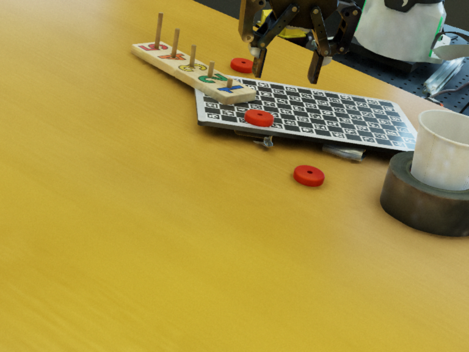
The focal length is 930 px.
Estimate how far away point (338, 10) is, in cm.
110.0
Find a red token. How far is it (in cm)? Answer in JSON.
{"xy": [253, 119], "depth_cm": 114.6}
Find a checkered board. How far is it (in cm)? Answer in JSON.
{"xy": [376, 128], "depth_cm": 123.0}
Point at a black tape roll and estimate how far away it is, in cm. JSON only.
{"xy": [441, 218], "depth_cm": 102.8}
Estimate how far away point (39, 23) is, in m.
1.37
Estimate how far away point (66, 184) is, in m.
0.98
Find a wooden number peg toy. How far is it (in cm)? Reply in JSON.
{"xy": [167, 56], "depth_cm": 130.8}
